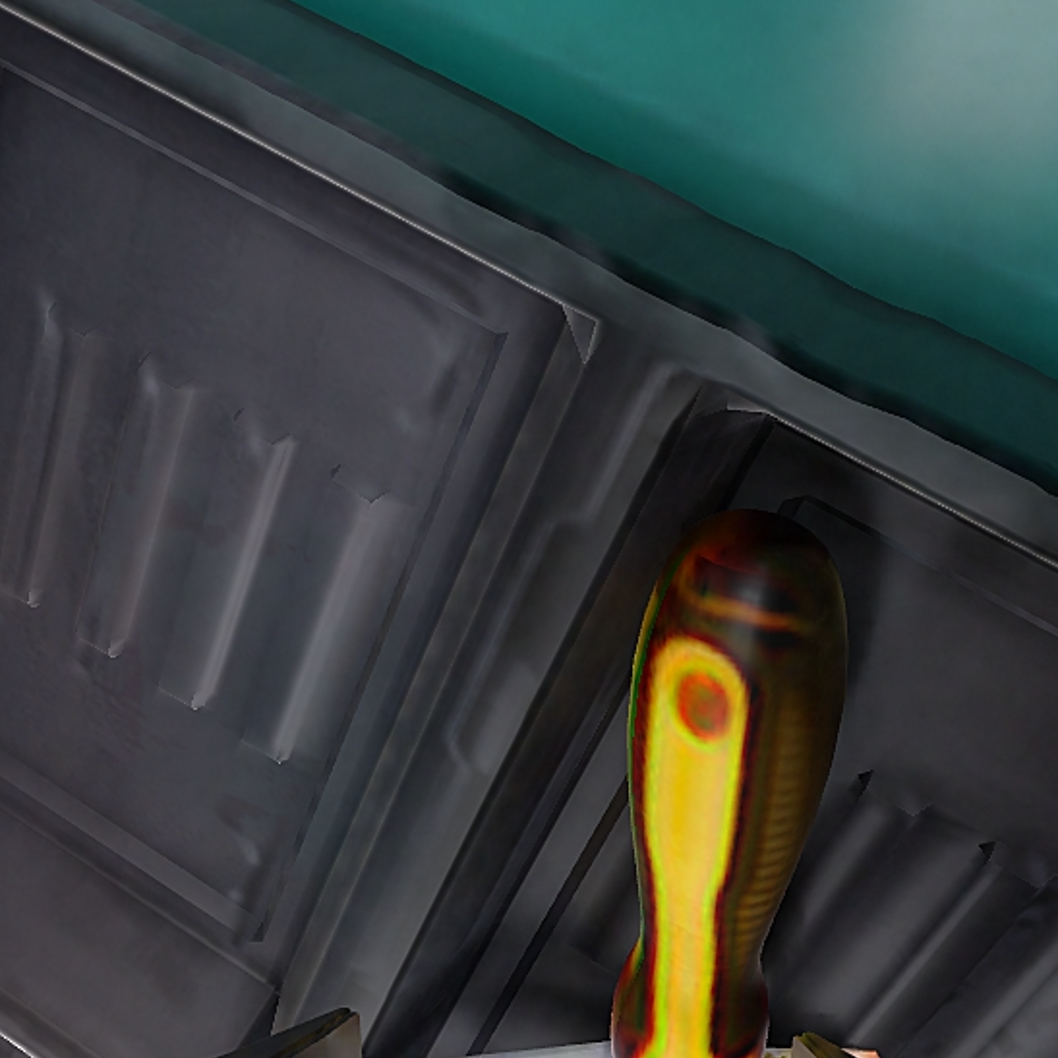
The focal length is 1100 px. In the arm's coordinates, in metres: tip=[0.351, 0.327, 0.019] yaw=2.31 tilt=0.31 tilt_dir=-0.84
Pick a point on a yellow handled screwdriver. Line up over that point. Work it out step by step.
Yellow handled screwdriver: pixel (757, 757)
Spot straight below the gripper: (655, 848)
Error right in the image ≈ 0.015 m
Error up in the image ≈ 0.023 m
Image right, in the arm's axes = (cos(yaw), sin(yaw)) = (cos(2.31), sin(2.31)) = (-0.674, 0.739)
Image up, in the arm's axes = (-sin(yaw), cos(yaw)) = (-0.739, -0.674)
Move = error right × image right + error up × image up = 0.015 × (-0.674, 0.739) + 0.023 × (-0.739, -0.674) = (-0.027, -0.004) m
Goal = tip + move = (0.351, 0.327) + (-0.027, -0.004) = (0.324, 0.323) m
Length of the move = √((-0.027)² + (-0.004)²) = 0.027 m
Already lined up (within 0.02 m)? 0.027 ≥ 0.02, so no
